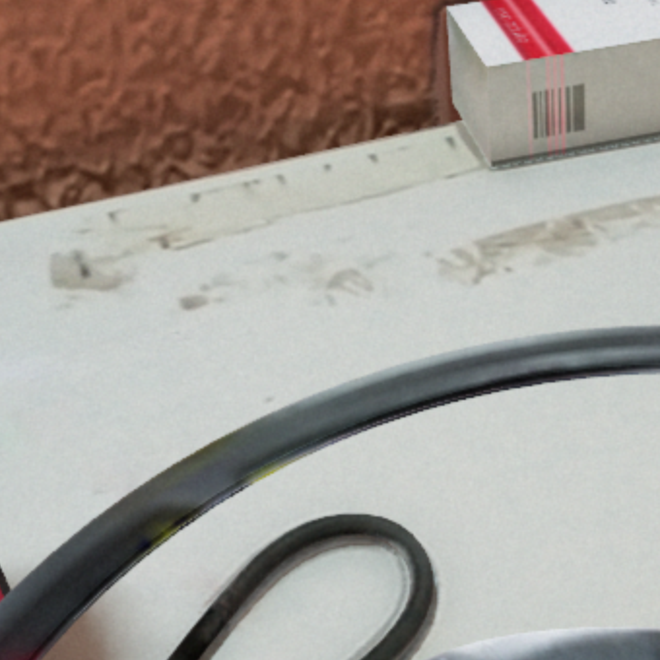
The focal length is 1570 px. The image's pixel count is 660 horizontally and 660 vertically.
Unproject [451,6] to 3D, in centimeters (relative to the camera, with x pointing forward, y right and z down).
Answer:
(44.8, 3.5, -9.3)

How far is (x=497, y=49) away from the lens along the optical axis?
0.422m

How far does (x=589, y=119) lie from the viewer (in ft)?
1.406

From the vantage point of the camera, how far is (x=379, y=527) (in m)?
0.309

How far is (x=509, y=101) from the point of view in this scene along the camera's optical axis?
42.1cm

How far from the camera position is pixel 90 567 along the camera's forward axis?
4.00 inches

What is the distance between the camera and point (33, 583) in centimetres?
10.1

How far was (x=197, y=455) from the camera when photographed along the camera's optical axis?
0.109 meters

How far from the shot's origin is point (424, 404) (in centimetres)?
11.1

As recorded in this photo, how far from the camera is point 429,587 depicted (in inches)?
11.63

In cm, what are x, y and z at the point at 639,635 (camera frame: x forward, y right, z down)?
(9.6, 1.9, 1.9)
